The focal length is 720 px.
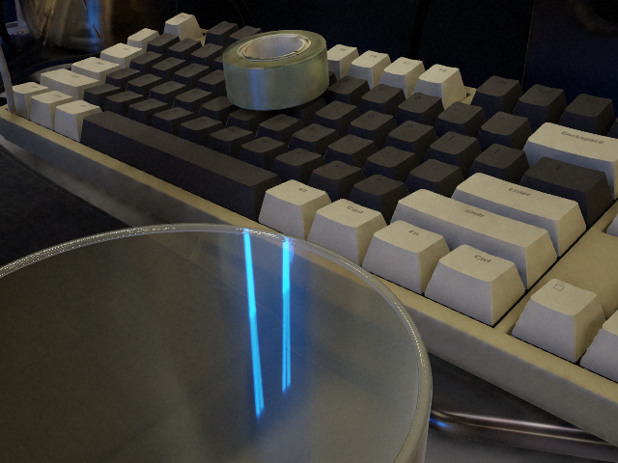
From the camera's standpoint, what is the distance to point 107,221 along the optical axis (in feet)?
0.887

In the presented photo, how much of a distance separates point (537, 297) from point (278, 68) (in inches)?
6.01

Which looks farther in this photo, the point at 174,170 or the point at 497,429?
the point at 174,170

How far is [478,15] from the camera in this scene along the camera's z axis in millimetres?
380

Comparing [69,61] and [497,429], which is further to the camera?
[69,61]

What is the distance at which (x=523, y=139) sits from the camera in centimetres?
26.9

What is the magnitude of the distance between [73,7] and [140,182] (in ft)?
0.621

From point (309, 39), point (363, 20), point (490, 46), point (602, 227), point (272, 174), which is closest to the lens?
point (602, 227)

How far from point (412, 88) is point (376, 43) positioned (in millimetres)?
123

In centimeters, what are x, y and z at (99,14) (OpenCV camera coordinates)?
(-12.3, -12.8, 42.3)

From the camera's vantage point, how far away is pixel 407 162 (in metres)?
0.262

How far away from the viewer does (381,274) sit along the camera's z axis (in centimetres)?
22.4

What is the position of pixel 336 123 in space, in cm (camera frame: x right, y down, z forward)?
(1.1, -4.4, 29.4)

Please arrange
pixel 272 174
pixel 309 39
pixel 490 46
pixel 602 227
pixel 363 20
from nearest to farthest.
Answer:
pixel 602 227 → pixel 272 174 → pixel 309 39 → pixel 490 46 → pixel 363 20

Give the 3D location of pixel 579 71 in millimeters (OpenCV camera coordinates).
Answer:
(108, -64, 291)

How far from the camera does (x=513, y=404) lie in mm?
206

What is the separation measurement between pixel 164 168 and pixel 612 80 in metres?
0.179

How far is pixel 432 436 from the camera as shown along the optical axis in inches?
8.20

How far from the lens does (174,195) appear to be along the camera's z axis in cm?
27.8

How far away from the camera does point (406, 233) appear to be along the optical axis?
8.79 inches

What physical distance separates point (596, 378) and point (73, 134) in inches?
9.79

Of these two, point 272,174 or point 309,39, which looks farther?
point 309,39

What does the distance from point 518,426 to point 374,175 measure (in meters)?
0.098
